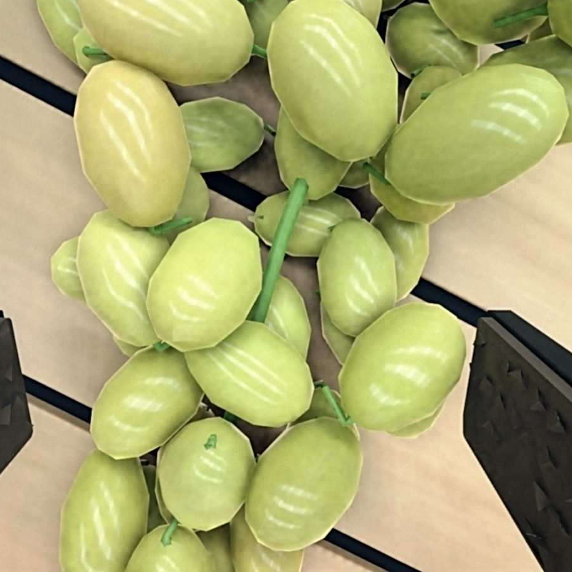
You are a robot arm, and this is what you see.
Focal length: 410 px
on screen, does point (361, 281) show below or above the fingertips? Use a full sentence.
In the picture, point (361, 281) is above the fingertips.
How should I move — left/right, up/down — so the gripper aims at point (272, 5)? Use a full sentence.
Lining the jaws up with point (272, 5) requires a translation of 5 mm right and 67 mm up.
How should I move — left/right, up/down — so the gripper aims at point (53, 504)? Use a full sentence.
Lining the jaws up with point (53, 504) requires a translation of 56 mm left and 54 mm down.
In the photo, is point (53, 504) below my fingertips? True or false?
True.
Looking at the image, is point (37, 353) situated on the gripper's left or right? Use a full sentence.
Relative to the end effector, point (37, 353) falls on the left.
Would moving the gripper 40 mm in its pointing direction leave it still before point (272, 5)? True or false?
False.
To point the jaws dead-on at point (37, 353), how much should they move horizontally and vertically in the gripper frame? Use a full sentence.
To line the gripper up with point (37, 353) in its own frame, it should move 60 mm left and 14 mm down.
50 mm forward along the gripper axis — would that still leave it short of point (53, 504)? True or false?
False.
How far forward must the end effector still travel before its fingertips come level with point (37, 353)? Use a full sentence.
The forward distance from the fingertips along the tool axis to point (37, 353) is 33 mm.
